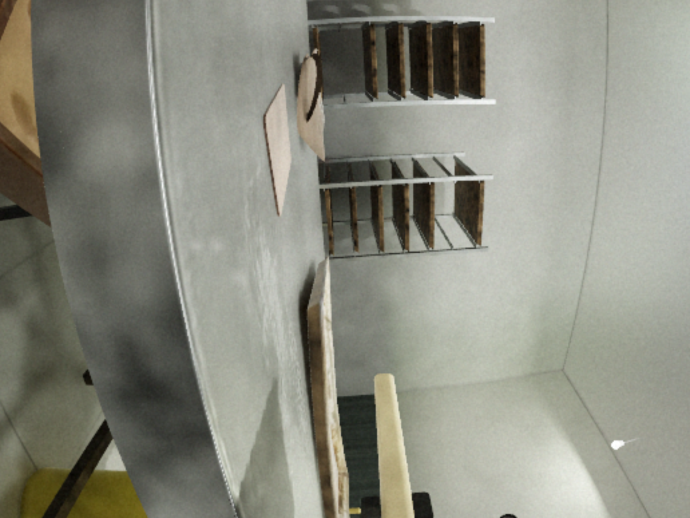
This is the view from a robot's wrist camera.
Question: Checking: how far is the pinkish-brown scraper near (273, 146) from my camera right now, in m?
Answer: around 0.342 meters

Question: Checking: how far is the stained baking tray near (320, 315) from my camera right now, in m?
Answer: around 0.471 meters

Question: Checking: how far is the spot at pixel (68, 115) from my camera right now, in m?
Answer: around 0.115 meters

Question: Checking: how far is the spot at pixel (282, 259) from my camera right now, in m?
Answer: around 0.380 meters

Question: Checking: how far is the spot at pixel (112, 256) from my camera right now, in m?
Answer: around 0.128 meters

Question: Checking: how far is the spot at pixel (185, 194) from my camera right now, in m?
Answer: around 0.142 meters

